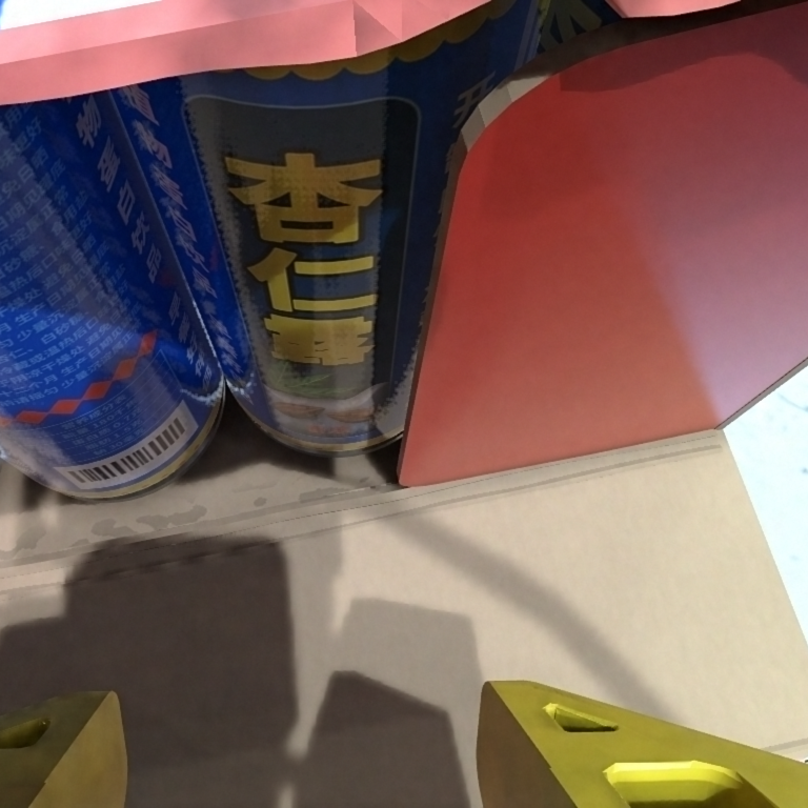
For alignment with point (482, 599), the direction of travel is right.
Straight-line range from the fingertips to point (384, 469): 0.09 m.
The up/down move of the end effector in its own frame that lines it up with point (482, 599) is 0.03 m down.
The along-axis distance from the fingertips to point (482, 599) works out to 0.07 m.
